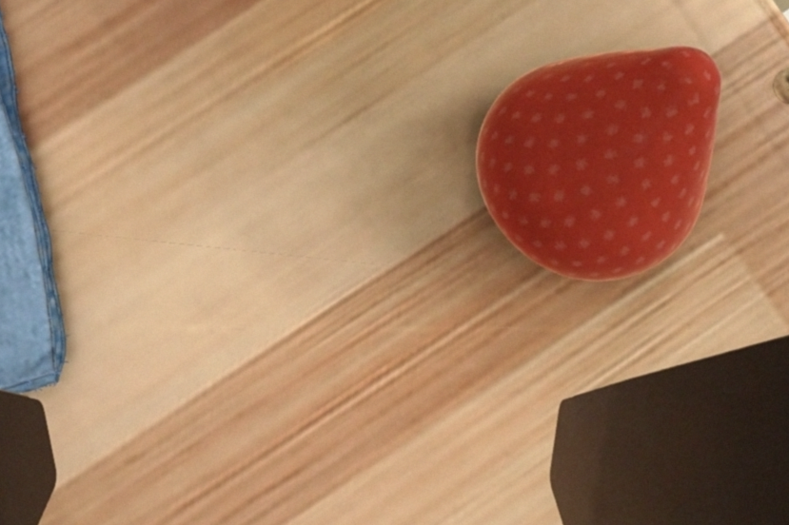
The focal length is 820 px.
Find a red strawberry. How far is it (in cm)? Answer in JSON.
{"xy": [600, 154], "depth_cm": 13.0}
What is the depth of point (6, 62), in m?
0.165
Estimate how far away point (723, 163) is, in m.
0.169
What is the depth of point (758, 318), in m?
0.167
